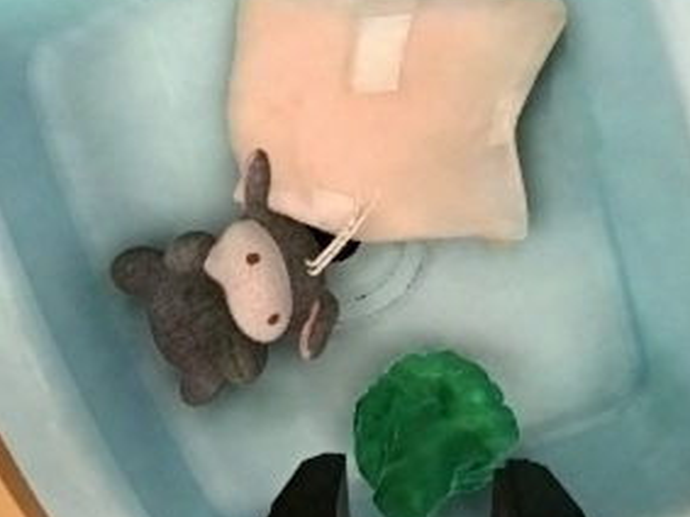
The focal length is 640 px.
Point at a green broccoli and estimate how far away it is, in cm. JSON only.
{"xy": [432, 437], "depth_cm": 17.0}
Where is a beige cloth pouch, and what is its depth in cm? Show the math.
Pixel: (403, 128)
Endpoints: (229, 95), (516, 123)
Size in the image = √((516 - 229)² + (123 - 95)²) = 288 px
Physical size ≈ 8.0 cm
Depth = focal length × physical size / size in the image = 640 × 8.0 / 288 = 17.8 cm
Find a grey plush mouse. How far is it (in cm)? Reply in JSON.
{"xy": [208, 325], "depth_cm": 18.1}
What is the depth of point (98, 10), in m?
0.174
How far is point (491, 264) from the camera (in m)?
0.198
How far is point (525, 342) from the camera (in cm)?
20.4
